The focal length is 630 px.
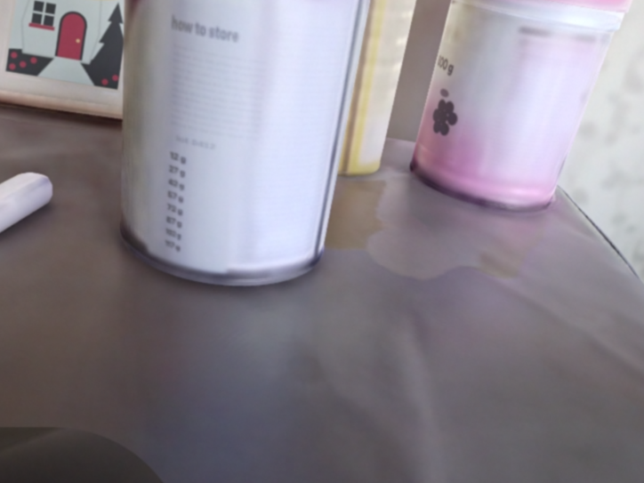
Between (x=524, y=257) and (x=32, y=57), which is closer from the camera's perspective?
(x=524, y=257)

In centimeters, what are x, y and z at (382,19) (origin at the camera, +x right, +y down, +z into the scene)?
(4.5, -16.4, 47.8)

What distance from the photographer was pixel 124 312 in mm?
301

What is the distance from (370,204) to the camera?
0.482 m

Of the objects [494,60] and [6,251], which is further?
[494,60]

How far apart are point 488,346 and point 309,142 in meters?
0.141

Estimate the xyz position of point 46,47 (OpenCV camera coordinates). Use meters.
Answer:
(-0.235, -0.165, 0.544)

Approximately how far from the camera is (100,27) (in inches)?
21.74

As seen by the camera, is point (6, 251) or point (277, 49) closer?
point (277, 49)

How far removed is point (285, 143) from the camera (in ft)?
1.026

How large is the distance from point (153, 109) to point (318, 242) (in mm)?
120

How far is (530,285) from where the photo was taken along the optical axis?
0.403 metres

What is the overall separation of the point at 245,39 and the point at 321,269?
143 millimetres

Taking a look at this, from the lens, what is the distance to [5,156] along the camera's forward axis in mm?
446

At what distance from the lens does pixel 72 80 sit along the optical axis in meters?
0.545

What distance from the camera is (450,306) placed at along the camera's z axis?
0.361 meters

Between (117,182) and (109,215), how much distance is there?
0.054 meters
